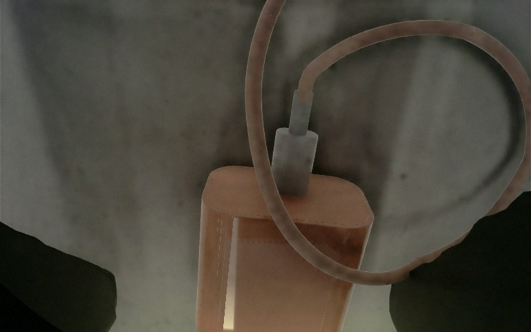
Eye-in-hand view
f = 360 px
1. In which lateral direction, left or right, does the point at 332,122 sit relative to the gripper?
Right.
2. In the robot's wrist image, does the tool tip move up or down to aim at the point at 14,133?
Up.
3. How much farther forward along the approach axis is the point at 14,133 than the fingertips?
0.9 centimeters.
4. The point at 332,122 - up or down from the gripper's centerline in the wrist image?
Up.
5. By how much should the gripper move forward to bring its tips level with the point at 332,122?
0.7 centimeters.
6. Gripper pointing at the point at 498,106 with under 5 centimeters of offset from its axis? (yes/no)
No.
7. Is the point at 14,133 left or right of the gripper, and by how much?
6.8 centimeters left.
